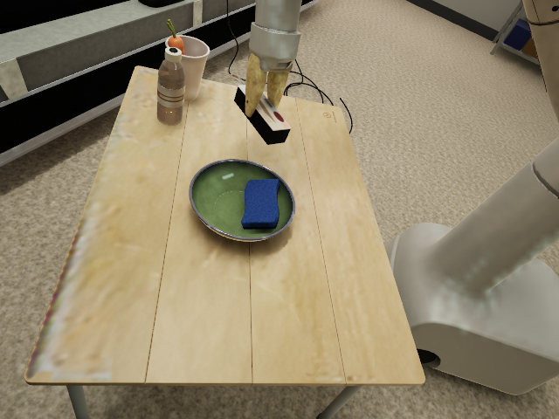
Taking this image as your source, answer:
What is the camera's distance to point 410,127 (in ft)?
6.947

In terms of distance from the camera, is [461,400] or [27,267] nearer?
[27,267]

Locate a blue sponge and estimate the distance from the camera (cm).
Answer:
(257, 203), 72.3 cm

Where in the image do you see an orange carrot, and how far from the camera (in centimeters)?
[173,42], 84.5 centimeters

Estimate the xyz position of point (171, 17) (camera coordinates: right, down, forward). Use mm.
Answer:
(-401, -715, 1364)

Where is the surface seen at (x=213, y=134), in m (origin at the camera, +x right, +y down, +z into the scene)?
(-0.159, -0.181, 0.888)

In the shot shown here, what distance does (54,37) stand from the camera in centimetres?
102.7

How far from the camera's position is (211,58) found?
6.625 feet

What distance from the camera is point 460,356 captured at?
1.016m

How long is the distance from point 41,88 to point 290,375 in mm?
1026

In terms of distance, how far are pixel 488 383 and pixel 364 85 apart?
1775mm

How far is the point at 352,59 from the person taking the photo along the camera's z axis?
2.511 m

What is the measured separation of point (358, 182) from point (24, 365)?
0.911 meters

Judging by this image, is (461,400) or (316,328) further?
(461,400)

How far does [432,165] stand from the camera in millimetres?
1913

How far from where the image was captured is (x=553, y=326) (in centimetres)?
100.9

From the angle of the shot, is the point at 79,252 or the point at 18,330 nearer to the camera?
the point at 79,252

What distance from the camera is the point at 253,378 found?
0.547 meters

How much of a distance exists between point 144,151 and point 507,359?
1.057m
